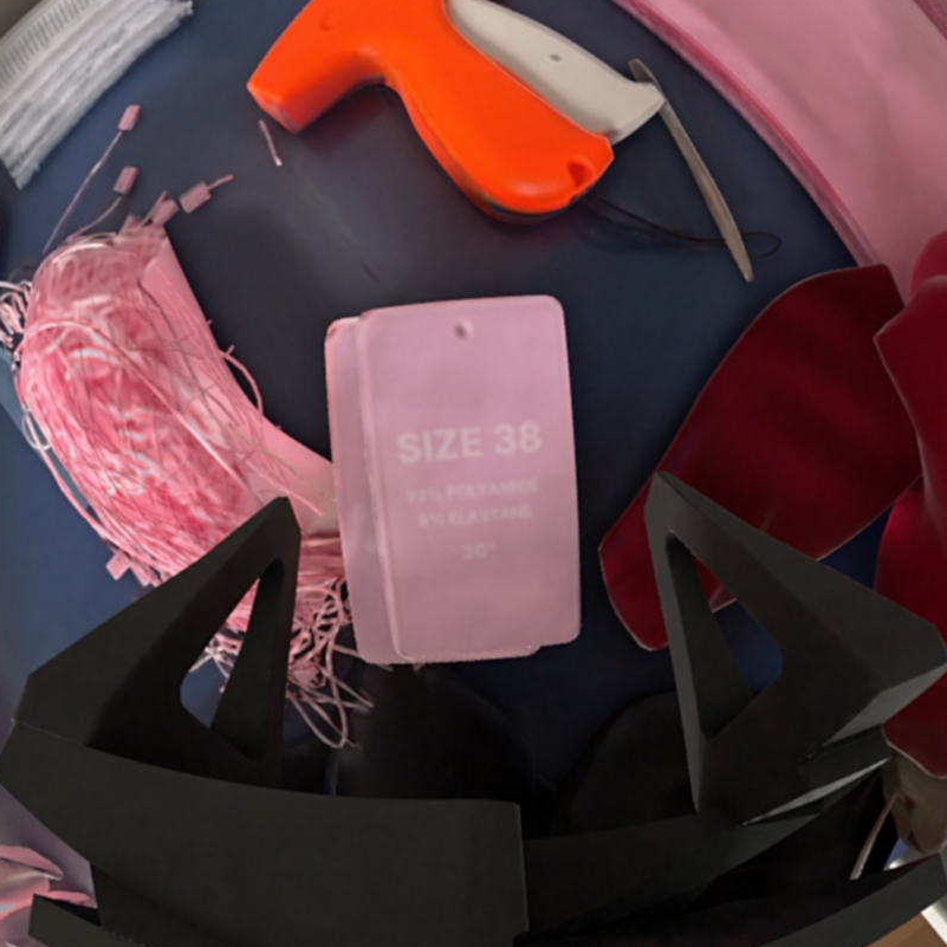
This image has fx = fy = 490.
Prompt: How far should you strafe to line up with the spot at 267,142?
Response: Just about 64 mm to the left.

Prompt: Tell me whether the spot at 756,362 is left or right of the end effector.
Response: Right, I think.

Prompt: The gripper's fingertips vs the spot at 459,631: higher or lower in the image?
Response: The gripper's fingertips are higher in the image.

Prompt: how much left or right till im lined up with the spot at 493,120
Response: 8 mm to the right or so.

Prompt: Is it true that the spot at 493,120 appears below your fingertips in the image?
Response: No.

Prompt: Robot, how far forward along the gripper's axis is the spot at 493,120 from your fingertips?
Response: Still 62 mm.

